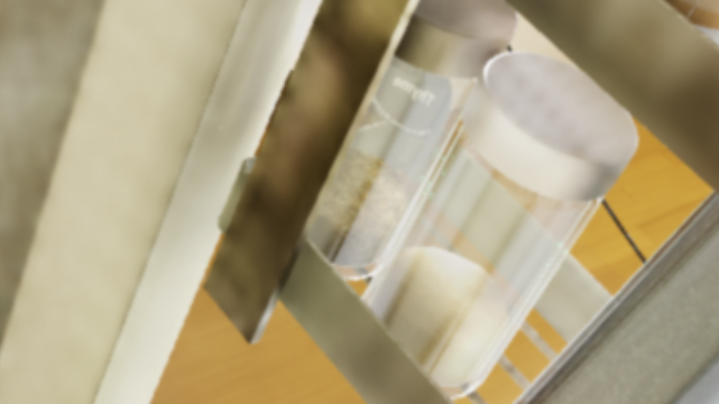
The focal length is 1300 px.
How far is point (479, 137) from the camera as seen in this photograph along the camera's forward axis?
31.5cm

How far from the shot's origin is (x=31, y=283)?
1.501 feet

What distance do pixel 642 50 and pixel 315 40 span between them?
9.7 cm

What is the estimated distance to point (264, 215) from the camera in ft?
1.22

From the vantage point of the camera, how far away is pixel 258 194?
37.0 cm

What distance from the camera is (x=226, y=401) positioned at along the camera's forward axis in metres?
2.21

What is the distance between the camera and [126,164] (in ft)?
1.31

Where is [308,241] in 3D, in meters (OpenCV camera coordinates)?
(-0.014, 0.011, 0.366)

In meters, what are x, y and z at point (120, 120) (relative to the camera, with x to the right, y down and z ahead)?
(-0.073, -0.025, 0.395)

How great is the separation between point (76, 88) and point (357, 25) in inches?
4.68

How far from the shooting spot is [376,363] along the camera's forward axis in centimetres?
35.7

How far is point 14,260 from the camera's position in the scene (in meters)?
0.45

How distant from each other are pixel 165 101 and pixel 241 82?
25 mm

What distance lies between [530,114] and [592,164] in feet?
0.06
